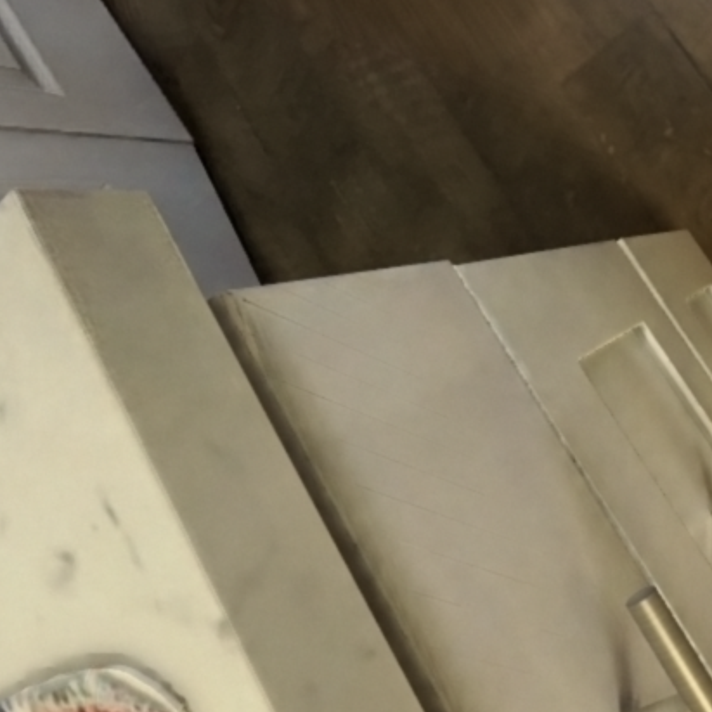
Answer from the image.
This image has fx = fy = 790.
* **the point at (558, 709) depth from viewpoint (cm):** 26
* **estimated depth of the point at (80, 7) (cm):** 135
* **depth at the point at (305, 219) (cm):** 128
* **the point at (293, 666) depth estimate (cm):** 18
* **depth at the point at (705, 226) (cm):** 93
* **the point at (184, 563) z distance from camera (cm):** 18
* **depth at the point at (234, 428) (cm):** 20
